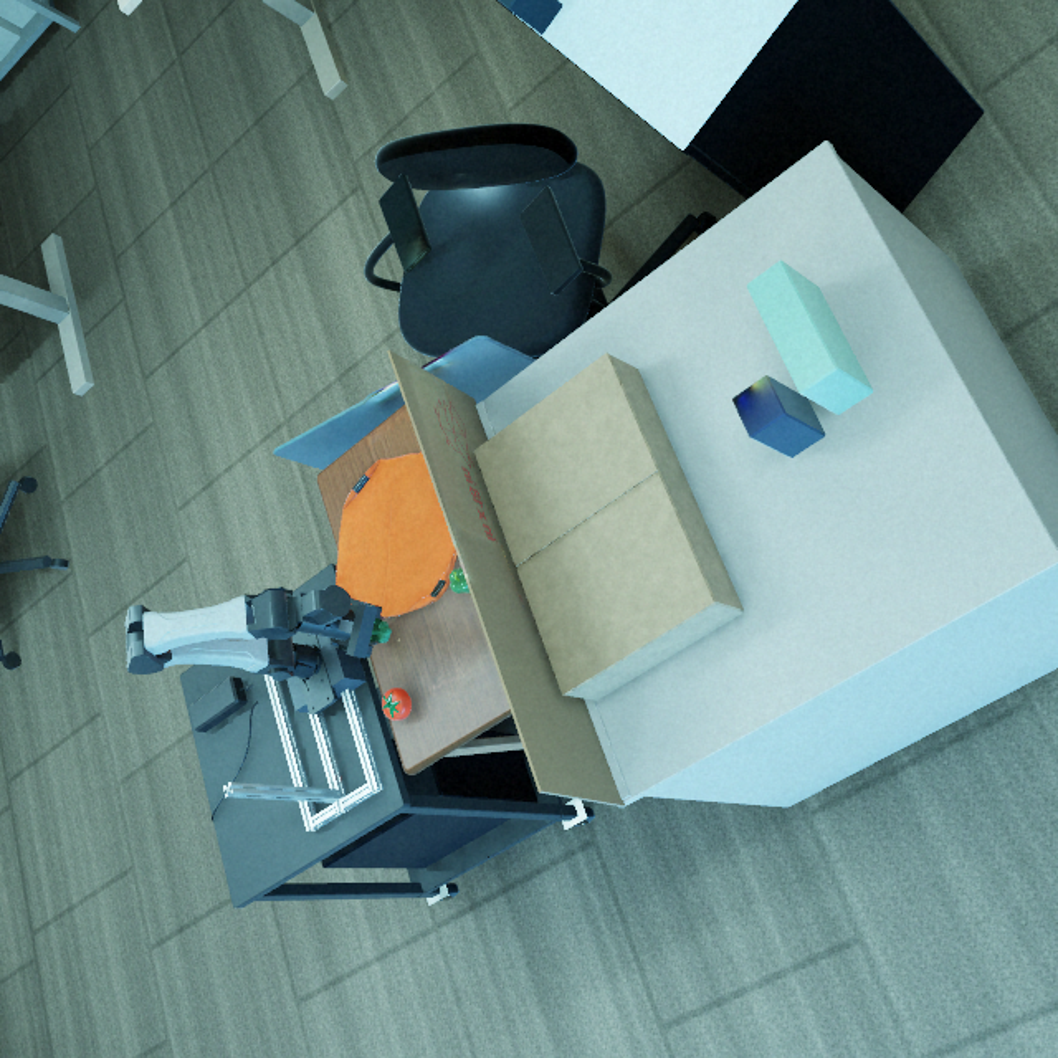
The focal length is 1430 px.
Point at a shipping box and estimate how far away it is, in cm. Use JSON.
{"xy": [622, 485], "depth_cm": 240.9}
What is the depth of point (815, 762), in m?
2.64
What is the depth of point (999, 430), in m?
2.23
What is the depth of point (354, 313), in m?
4.00
